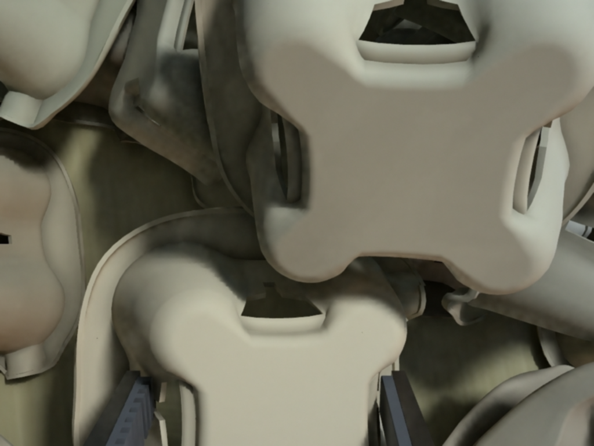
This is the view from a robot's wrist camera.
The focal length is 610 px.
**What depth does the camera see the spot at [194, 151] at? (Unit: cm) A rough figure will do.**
about 23 cm

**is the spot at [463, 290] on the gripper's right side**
yes

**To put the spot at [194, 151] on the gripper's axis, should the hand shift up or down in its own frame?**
up

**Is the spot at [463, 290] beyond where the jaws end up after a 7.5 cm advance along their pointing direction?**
no

